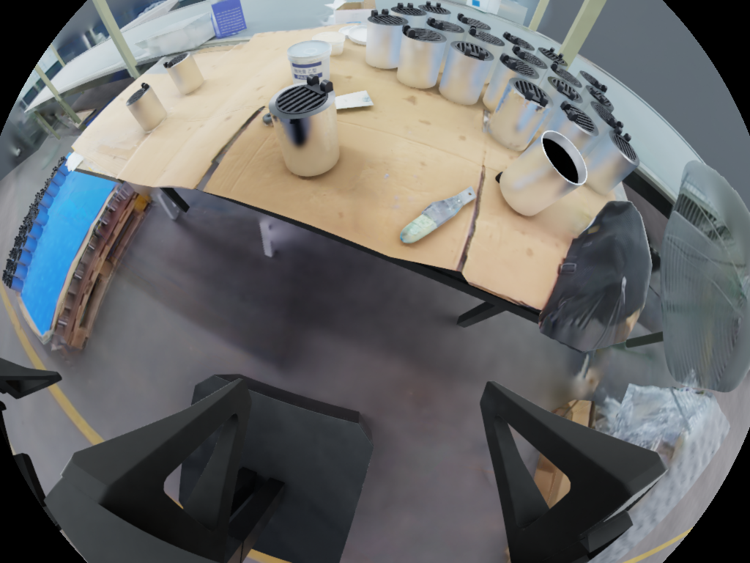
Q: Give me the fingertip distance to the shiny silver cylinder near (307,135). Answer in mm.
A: about 301 mm
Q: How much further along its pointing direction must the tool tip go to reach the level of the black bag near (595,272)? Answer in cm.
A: about 18.4 cm
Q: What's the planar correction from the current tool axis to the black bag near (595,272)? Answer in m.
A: 0.303 m right, 0.017 m down
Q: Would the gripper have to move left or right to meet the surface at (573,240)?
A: right
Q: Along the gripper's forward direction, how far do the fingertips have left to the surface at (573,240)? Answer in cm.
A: about 26.8 cm
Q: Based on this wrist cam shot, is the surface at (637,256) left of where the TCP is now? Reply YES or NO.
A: NO
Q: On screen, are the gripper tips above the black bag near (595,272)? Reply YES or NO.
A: NO
